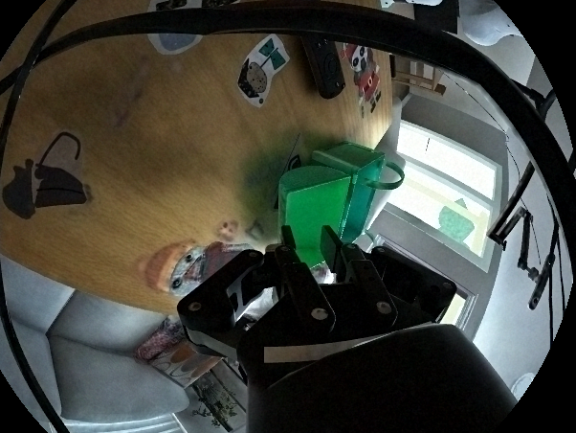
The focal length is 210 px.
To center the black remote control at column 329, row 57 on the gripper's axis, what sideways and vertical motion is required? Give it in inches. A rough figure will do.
To line the gripper up with the black remote control at column 329, row 57 in its own frame, it should move 1 in right and 6 in up.
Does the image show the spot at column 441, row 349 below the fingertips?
Yes.
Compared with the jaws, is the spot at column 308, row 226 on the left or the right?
Aligning the TCP with the spot at column 308, row 226 requires a shift to the right.
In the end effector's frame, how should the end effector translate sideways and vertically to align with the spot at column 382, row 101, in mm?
The alignment correction needed for the spot at column 382, row 101 in the gripper's frame is 173 mm right and 162 mm up.
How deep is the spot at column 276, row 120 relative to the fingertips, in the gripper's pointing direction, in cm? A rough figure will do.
Looking down the gripper's axis, the fingertips are behind the spot at column 276, row 120 by 4 cm.
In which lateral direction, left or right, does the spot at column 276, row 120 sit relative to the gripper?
With the gripper as reference, the spot at column 276, row 120 sits to the left.
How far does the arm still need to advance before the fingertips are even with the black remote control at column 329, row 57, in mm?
In the pointing direction, the distance still to close between the jaws and the black remote control at column 329, row 57 is 40 mm.
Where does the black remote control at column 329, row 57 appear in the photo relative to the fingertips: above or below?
The black remote control at column 329, row 57 appears above the fingertips in the photo.
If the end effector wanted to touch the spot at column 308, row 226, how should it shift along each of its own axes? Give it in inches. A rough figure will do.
The fingertips will meet the spot at column 308, row 226 after a gripper-frame move of 1 in right, 1 in down and 4 in forward.
